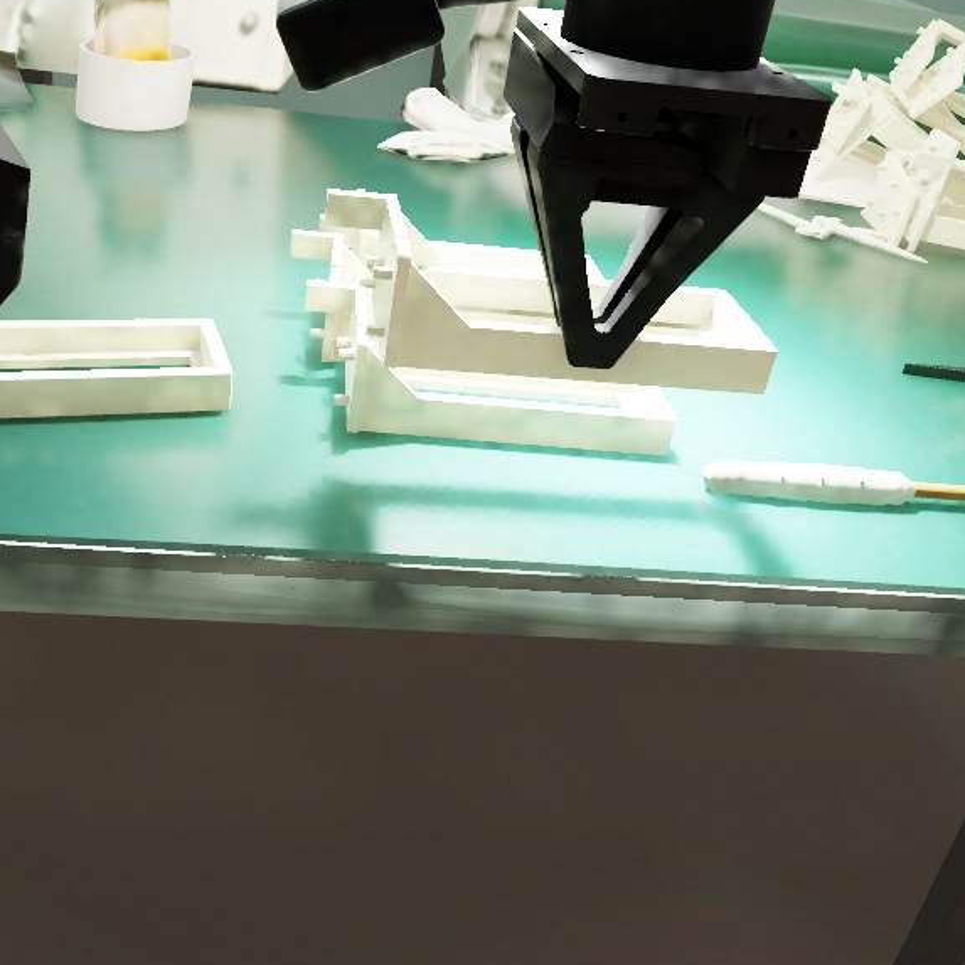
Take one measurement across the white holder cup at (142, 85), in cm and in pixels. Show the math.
Actual span: about 8.1 cm
Edge pixels: (77, 83), (191, 87)
Span in the image = sqrt((191 - 77)^2 + (87 - 83)^2) = 114 px
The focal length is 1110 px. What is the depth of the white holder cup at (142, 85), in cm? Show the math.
Distance = focal length * actual span / span in the image = 1110 * 8.1 / 114 = 78.9 cm
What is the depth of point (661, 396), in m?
0.460
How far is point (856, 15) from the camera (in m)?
1.036
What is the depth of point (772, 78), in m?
0.298
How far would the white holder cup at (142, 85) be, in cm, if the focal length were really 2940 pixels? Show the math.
Distance = focal length * actual span / span in the image = 2940 * 8.1 / 114 = 208.9 cm
